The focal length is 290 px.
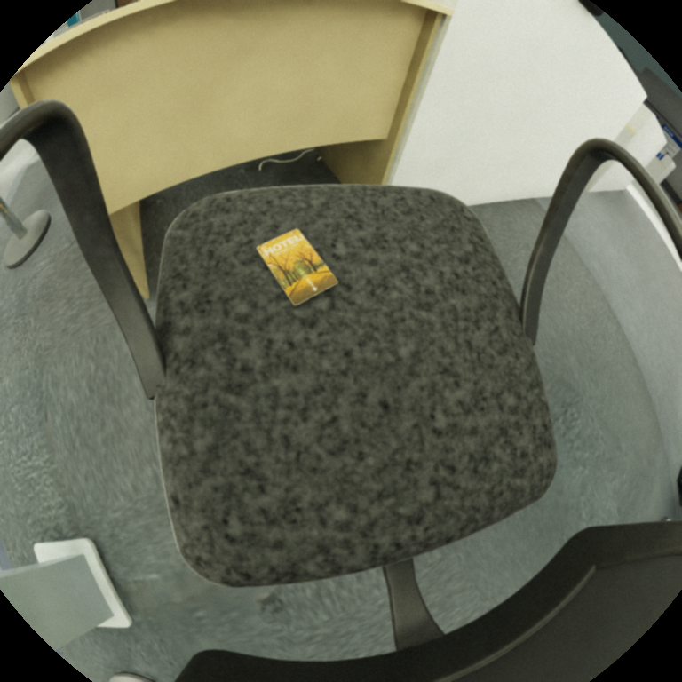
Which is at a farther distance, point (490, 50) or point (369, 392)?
point (490, 50)

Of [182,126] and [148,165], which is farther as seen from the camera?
[148,165]

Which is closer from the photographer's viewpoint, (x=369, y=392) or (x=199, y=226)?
(x=369, y=392)

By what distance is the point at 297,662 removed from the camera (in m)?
0.14

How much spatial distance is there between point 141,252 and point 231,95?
0.61 metres

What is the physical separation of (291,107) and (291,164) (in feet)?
1.95

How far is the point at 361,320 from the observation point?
29.5 centimetres

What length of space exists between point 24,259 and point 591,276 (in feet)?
9.03

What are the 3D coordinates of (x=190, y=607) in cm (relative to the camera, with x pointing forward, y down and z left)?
(45.2, 69.2, 39.1)

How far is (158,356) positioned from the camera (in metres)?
0.23

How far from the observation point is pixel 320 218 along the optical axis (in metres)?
0.33

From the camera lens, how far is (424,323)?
30.3cm

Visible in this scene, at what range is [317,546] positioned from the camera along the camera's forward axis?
0.20 metres

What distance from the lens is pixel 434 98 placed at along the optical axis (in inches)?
20.27

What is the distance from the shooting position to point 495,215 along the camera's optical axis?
1096mm

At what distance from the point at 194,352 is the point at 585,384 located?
126.8 cm

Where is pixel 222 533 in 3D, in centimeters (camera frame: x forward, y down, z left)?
(19.6, 16.4, 10.1)
